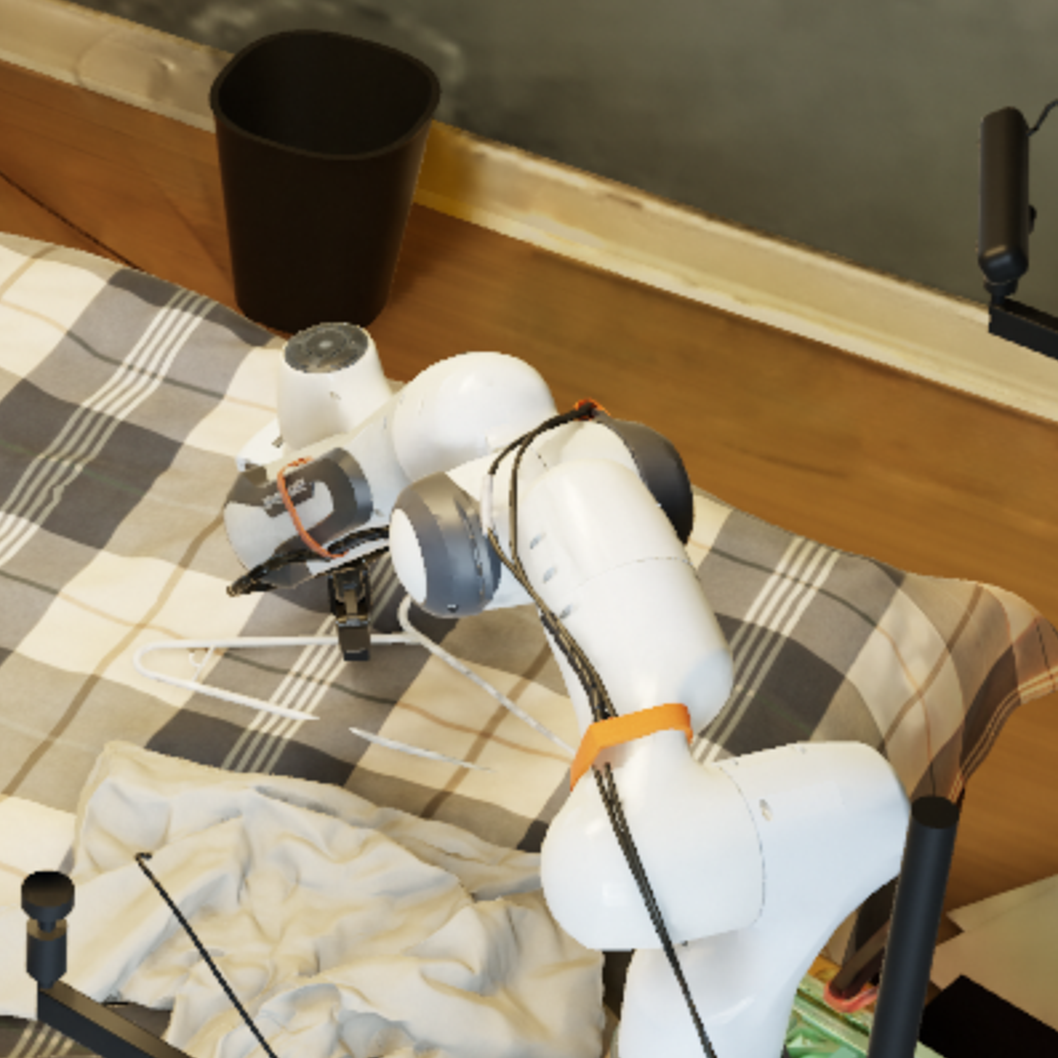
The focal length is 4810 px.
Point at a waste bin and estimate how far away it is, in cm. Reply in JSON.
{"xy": [355, 158], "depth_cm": 520.3}
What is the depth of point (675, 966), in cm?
310.8
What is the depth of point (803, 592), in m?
4.10
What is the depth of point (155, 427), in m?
4.25
